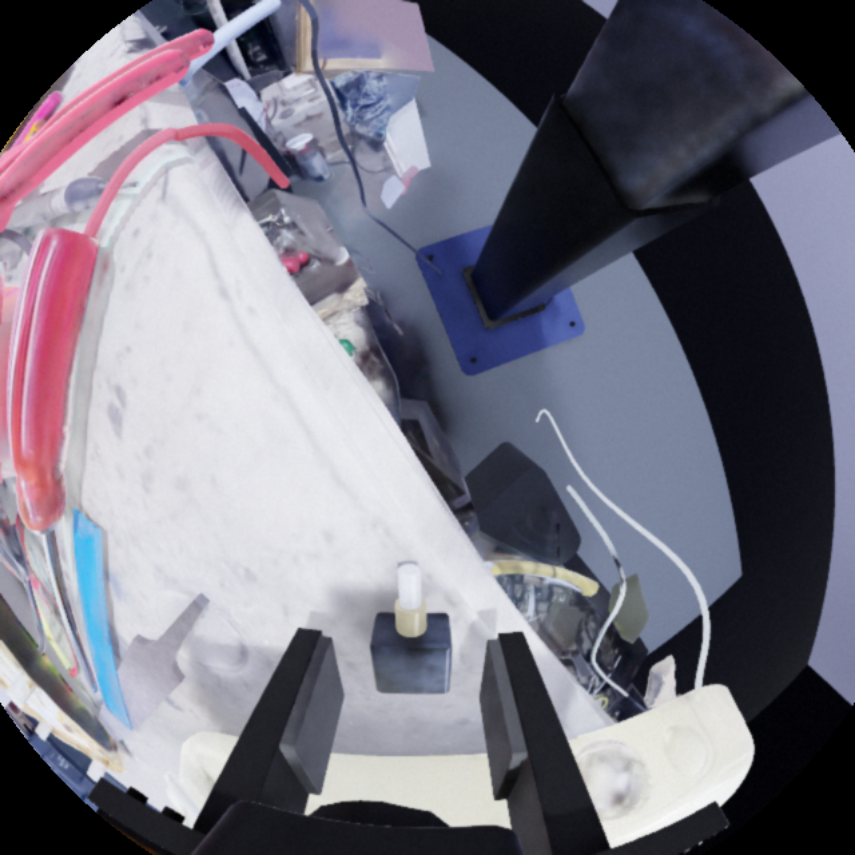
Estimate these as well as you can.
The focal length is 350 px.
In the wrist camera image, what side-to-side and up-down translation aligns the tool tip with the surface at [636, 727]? right 11.0cm, down 8.8cm
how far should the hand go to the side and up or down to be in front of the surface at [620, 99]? right 16.2cm, up 31.7cm
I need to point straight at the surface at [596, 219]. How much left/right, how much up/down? right 18.0cm, up 24.7cm
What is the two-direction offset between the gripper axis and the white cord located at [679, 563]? right 27.4cm, down 10.9cm
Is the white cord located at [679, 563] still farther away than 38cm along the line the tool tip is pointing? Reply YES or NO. NO
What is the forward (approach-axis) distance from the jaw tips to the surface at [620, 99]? approx. 13.3cm
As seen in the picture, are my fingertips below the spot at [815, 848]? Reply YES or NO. NO
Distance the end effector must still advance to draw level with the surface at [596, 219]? approx. 25.1cm
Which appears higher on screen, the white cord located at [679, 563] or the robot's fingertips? the white cord located at [679, 563]
